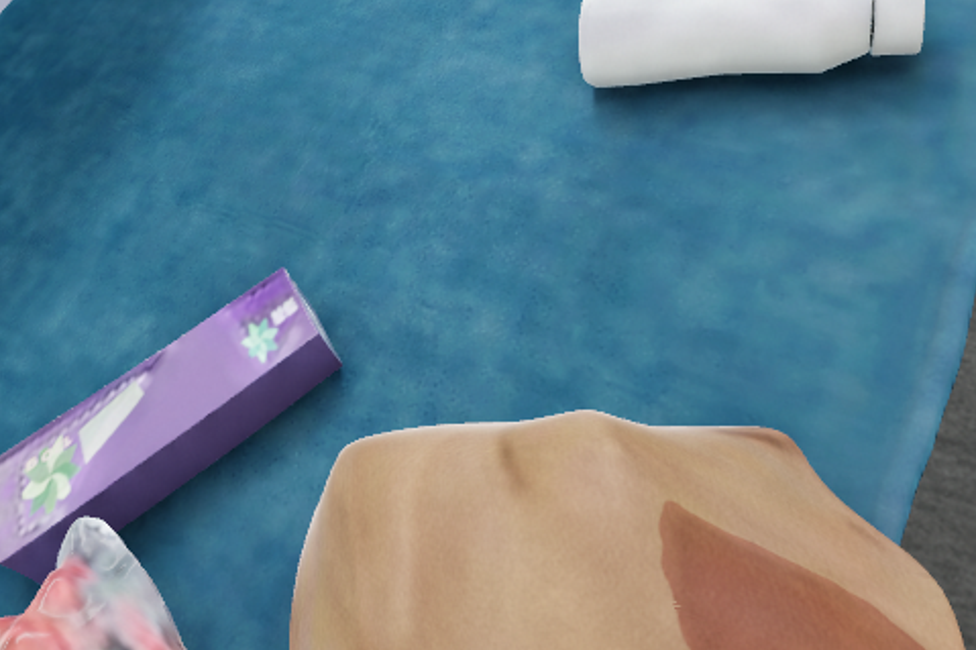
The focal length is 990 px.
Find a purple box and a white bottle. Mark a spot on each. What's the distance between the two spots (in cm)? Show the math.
Purple box: pixel (133, 443), depth ≈ 47.3 cm
White bottle: pixel (691, 9), depth ≈ 49.3 cm
Difference in the image plane ≈ 34.4 cm
Depth difference = 49.3 - 47.3 = 2.0 cm
Total distance = √(difference in the image plane² + depth difference²) = √(34.4² + 2.0²) = 34.5 cm
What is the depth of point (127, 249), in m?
0.600
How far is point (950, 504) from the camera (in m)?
1.057
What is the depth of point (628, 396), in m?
0.441
